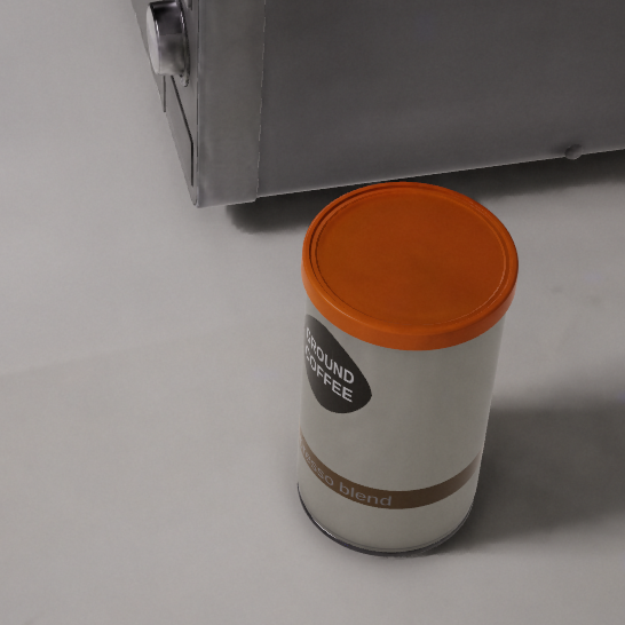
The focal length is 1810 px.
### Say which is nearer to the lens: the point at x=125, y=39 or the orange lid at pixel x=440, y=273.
the orange lid at pixel x=440, y=273

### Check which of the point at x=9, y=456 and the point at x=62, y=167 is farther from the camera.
the point at x=62, y=167

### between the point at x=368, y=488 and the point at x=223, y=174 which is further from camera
the point at x=223, y=174

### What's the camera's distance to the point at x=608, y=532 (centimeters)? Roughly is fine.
about 72 centimetres

